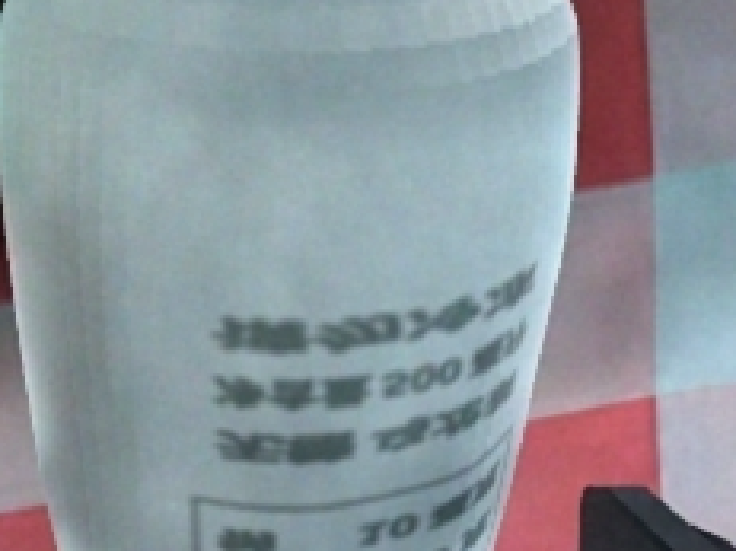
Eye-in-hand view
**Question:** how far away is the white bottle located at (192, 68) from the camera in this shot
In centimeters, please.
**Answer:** 8.0

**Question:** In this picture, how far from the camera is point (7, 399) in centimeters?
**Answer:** 16.1

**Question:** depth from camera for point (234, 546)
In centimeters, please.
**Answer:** 10.1

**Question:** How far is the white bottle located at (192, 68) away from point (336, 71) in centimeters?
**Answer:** 1.1

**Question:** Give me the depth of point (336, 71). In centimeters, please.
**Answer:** 8.0

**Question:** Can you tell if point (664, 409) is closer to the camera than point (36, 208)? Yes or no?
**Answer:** No

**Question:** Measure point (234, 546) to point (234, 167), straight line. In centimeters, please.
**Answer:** 4.0

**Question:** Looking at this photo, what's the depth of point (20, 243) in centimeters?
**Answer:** 9.8

